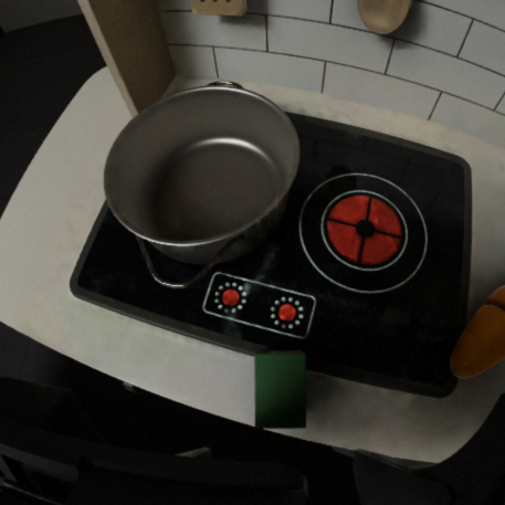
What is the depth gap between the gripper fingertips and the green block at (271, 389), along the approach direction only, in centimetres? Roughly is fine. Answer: 3 centimetres.
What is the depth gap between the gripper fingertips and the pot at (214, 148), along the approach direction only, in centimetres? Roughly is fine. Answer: 17 centimetres.
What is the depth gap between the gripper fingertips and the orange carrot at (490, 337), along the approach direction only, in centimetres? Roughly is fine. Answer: 5 centimetres.
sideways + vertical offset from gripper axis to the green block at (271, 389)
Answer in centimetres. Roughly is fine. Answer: Left 1 centimetre / up 2 centimetres.
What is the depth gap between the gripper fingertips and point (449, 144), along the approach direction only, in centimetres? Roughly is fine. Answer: 18 centimetres.
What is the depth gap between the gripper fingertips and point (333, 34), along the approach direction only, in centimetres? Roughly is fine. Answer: 16 centimetres.
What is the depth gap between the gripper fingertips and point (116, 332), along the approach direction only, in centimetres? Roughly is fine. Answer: 8 centimetres.
